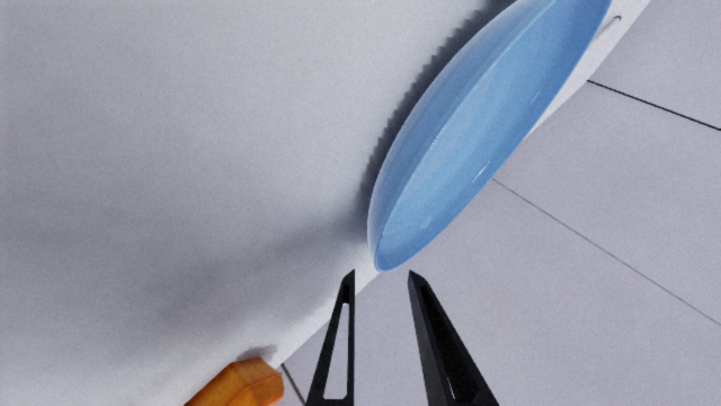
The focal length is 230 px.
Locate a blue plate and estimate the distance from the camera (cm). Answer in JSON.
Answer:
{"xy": [425, 185], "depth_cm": 19.2}

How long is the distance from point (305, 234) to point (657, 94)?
751mm

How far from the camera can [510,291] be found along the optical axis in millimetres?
298

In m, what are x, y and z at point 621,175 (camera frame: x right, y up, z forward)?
(0.433, 0.046, 0.390)

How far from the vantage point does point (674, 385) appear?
0.243 m

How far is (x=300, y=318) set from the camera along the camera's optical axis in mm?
201

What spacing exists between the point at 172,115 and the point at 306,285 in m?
0.137

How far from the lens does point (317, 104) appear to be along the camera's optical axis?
73 mm

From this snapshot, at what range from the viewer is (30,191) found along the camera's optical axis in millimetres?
43

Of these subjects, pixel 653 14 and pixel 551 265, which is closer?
pixel 551 265

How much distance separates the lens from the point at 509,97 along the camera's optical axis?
0.191 metres

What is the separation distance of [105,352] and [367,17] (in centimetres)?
13.5

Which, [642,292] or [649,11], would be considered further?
[649,11]

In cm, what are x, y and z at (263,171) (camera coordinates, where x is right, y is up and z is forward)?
(-3.1, 1.0, 7.5)

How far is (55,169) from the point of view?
0.043 meters

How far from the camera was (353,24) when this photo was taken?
6.4 centimetres

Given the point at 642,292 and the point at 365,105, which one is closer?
the point at 365,105

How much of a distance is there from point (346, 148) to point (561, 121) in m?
0.567
